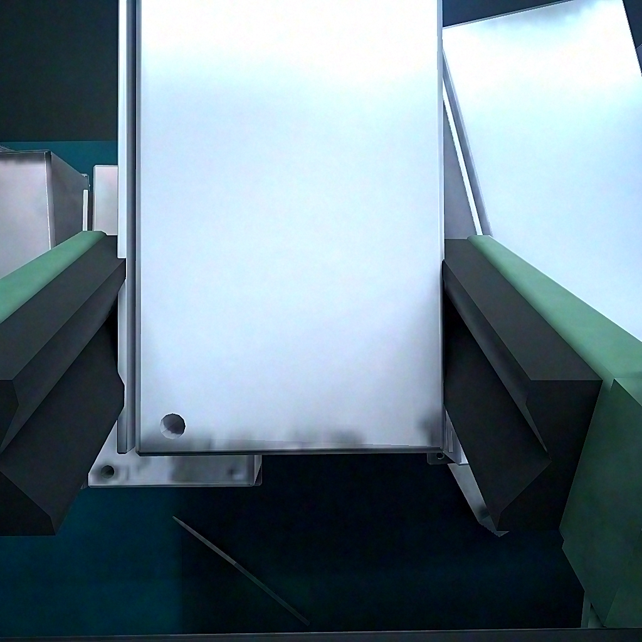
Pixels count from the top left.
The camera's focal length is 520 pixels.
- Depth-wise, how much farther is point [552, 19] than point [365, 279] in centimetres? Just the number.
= 5.0
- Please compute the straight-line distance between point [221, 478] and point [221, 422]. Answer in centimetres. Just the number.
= 8.4
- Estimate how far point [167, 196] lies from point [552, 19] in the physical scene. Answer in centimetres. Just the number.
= 11.5
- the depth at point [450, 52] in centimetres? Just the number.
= 13.5
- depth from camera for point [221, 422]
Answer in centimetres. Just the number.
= 8.4
